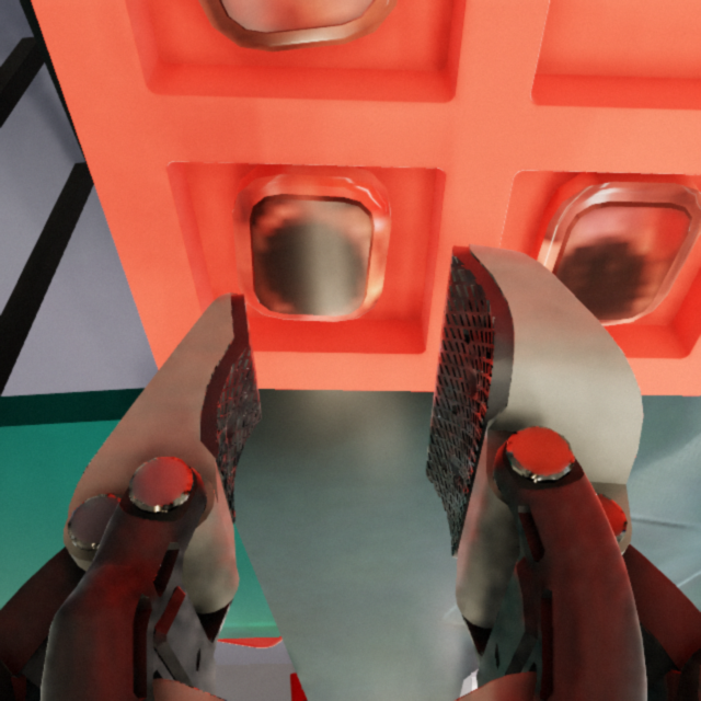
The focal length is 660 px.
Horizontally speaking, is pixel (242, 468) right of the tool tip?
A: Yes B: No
B
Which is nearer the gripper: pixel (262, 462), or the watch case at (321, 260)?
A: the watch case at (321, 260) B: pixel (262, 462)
A
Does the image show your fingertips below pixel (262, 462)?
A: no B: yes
A
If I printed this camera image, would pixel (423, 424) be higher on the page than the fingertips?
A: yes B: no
B
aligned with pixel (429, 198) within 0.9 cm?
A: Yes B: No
B
